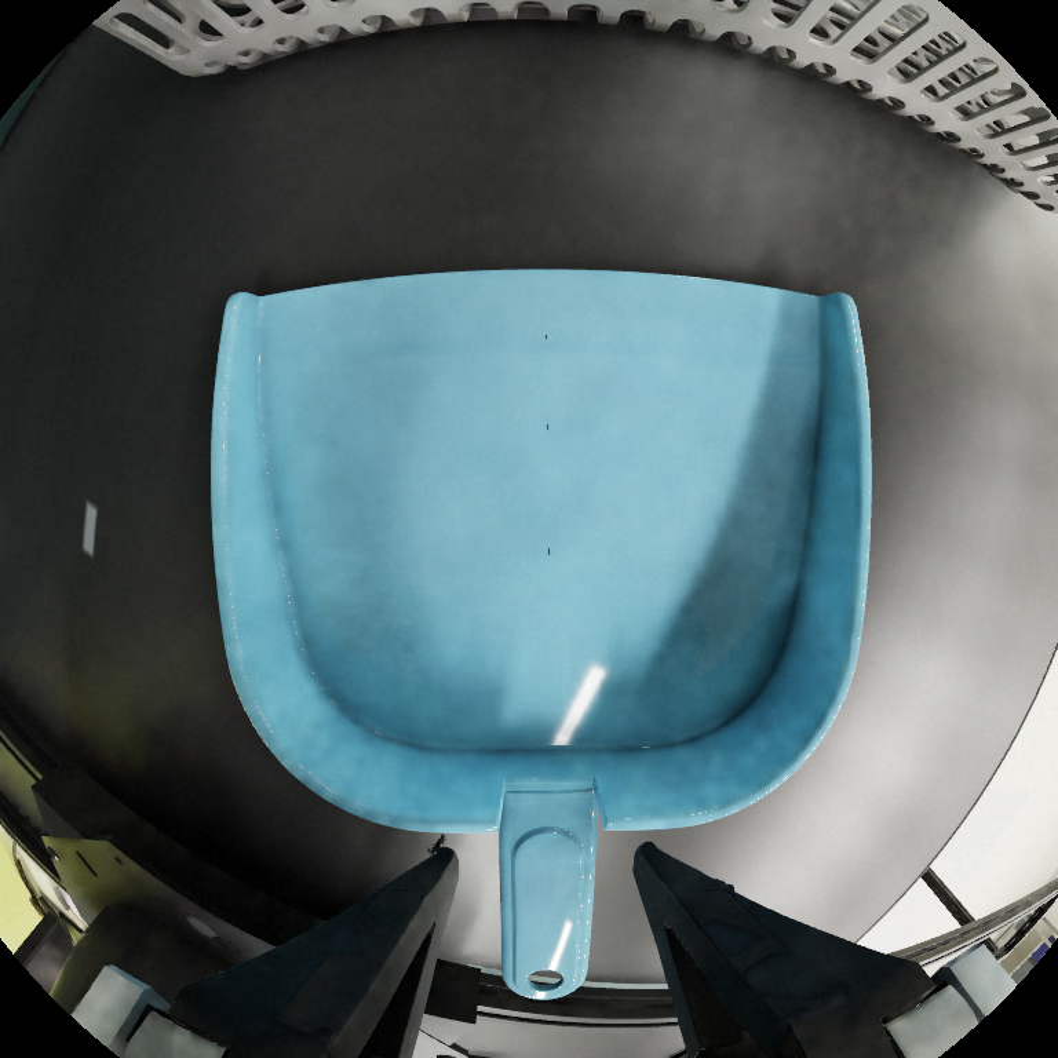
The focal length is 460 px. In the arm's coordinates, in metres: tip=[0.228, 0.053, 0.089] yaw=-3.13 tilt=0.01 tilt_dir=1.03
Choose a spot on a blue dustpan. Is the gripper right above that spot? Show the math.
Blue dustpan: at (478, 499)
Where the gripper would land: (545, 803)
Error right in the picture ≈ -0.016 m
Error up in the picture ≈ 0.089 m
Picture right, in the arm's axes = (cos(yaw), sin(yaw)) = (cos(-3.13), sin(-3.13)) = (-1.000, -0.012)
Picture up, in the arm's axes = (-sin(yaw), cos(yaw)) = (0.012, -1.000)
Move = error right × picture right + error up × picture up = -0.016 × (-1.000, -0.012) + 0.089 × (0.012, -1.000) = (0.017, -0.089) m
New position = tip + move = (0.228, 0.053) + (0.017, -0.089) = (0.245, -0.036) m
Length of the move = √(0.017² + (-0.089)²) = 0.091 m
Lined up (within 0.02 m)? 0.091 ≥ 0.02, so no
